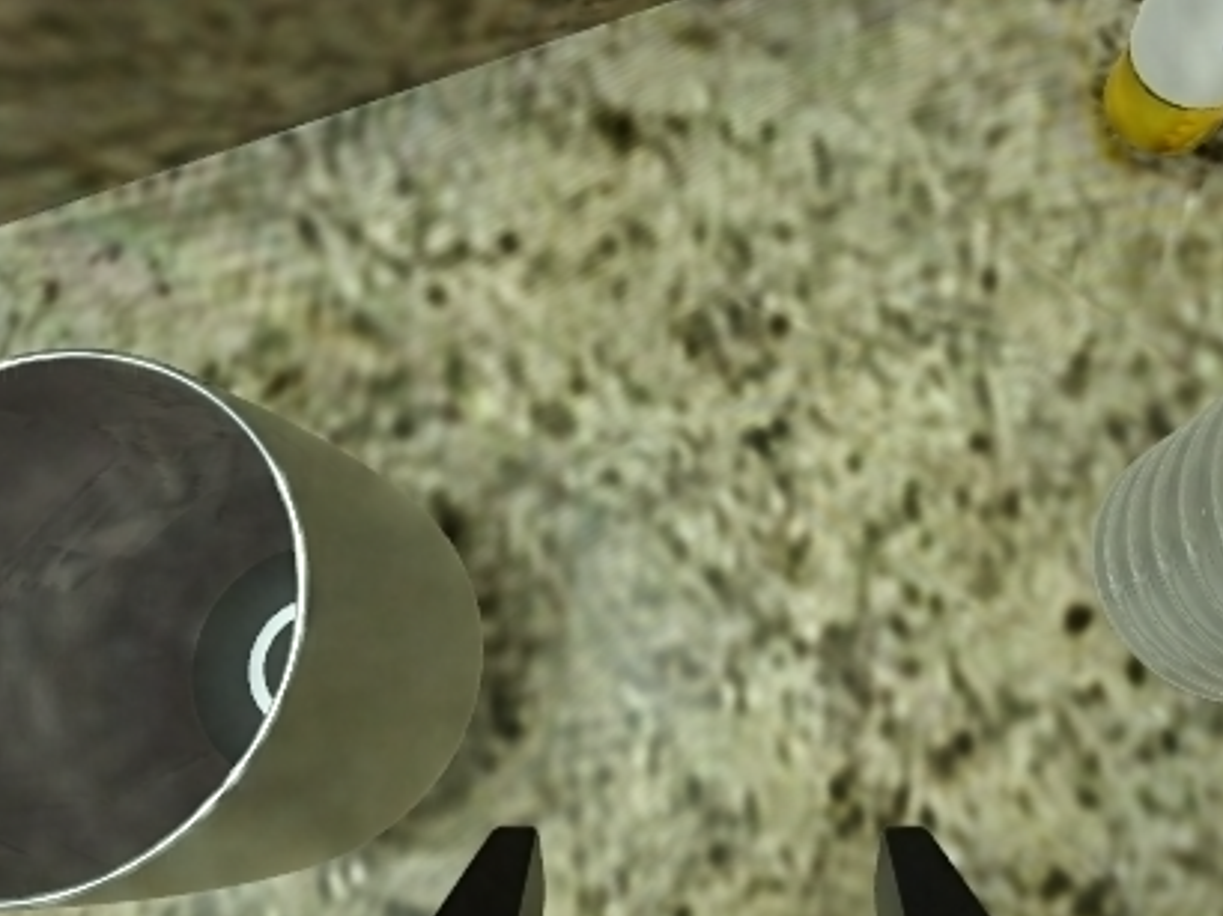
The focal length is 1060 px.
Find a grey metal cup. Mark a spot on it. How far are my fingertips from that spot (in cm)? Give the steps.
Where the fingertips would meet: pixel (709, 858), depth ≈ 10.4 cm
Grey metal cup: pixel (243, 589), depth ≈ 24.7 cm
Ahead = object depth - fingertip depth = 24.7 - 10.4 = 14.3 cm
Right of the fingertips ≈ -10.7 cm
Down from the fingertips ≈ -1.1 cm
Distance = √(ahead² + right² + down²) = √(14.3² + (-10.7)² + (-1.1)²) = 17.9 cm
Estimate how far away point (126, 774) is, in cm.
22.2
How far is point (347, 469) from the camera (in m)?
0.182
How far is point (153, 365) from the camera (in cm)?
15.6
